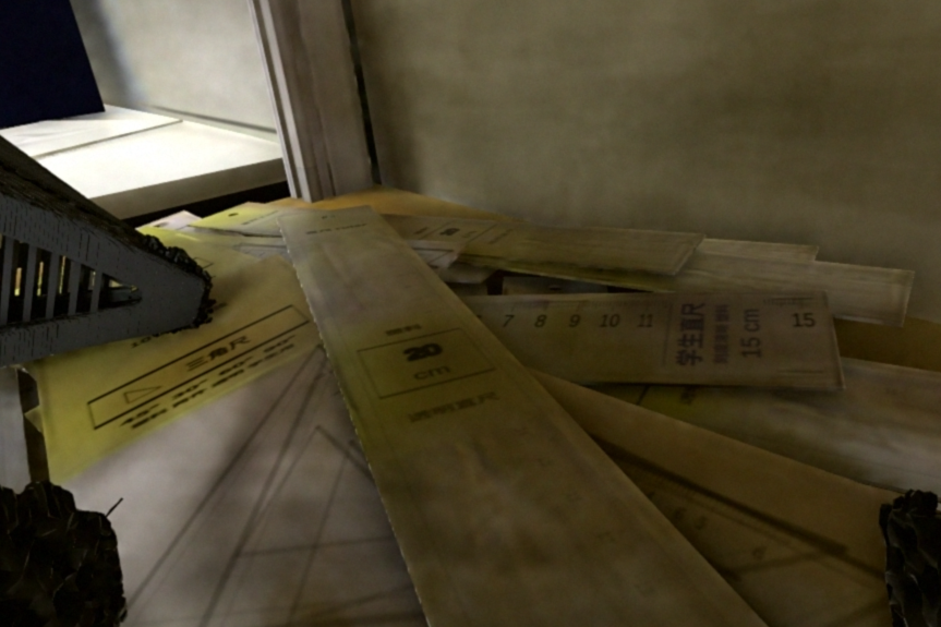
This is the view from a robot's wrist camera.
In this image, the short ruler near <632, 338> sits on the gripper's right.
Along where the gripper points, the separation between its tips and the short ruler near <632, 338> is 3.6 inches.
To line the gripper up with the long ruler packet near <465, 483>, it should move 0.3 inches left and 0.0 inches up.
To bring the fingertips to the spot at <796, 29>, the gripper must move 3.7 inches right, 4.6 inches up and 6.0 inches forward.
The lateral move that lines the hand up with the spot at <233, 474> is 2.2 inches left.
